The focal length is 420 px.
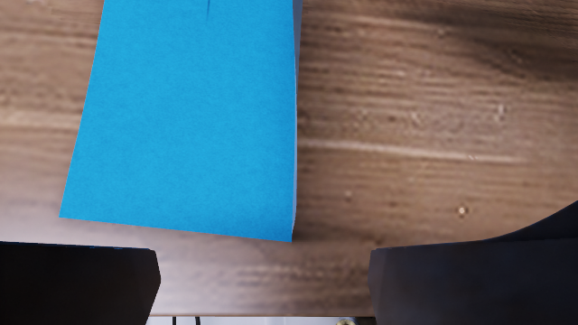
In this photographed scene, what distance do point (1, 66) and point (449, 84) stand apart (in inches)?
12.13

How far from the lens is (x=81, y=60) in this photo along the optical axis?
0.892 ft

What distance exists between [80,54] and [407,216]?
0.241m

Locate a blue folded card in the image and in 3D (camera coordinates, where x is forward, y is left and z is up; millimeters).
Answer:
(214,140), at (270, 48, 14)

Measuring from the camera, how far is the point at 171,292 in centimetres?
23.9

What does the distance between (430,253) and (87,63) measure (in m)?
0.268

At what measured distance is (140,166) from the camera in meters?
0.256

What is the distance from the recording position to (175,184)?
0.256 meters

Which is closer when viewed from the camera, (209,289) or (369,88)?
(209,289)

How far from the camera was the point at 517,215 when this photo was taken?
294 mm

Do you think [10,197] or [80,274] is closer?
[80,274]

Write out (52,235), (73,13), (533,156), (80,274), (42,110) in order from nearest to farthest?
(80,274) < (52,235) < (42,110) < (73,13) < (533,156)

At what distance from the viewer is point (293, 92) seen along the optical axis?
0.953 ft

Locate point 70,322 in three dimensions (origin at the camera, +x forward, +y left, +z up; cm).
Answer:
(7.2, 3.8, -2.8)

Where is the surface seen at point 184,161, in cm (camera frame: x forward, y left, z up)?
(26.2, 6.6, 0.1)

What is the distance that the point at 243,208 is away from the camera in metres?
0.259

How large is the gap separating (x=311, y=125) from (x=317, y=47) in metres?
0.063

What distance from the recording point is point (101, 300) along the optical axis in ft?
0.270
